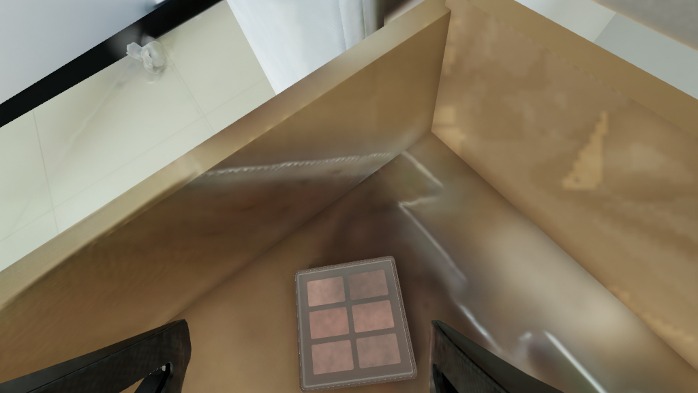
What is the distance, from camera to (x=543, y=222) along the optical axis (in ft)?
0.49

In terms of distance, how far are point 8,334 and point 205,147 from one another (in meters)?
0.10

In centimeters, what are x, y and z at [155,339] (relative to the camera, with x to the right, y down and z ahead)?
(-5.1, 3.8, 7.1)

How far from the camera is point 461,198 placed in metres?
0.17

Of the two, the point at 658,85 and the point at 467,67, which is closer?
the point at 658,85

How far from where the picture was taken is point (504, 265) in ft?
0.49

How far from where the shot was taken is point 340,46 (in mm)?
135

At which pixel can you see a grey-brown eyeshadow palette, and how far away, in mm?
(359, 321), 136 mm

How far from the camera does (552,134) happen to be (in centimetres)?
11.1

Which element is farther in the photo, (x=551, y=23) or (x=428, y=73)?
(x=428, y=73)

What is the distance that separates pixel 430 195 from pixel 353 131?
69 millimetres

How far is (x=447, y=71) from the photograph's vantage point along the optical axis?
5.51 inches

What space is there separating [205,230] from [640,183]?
0.17 metres

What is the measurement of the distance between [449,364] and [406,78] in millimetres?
118

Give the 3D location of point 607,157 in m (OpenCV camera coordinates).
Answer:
(0.095, -0.014, 0.098)

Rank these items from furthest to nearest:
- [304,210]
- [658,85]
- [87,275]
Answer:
[304,210] → [87,275] → [658,85]

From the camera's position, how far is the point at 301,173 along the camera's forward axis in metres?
0.14

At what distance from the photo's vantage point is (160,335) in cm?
7.3
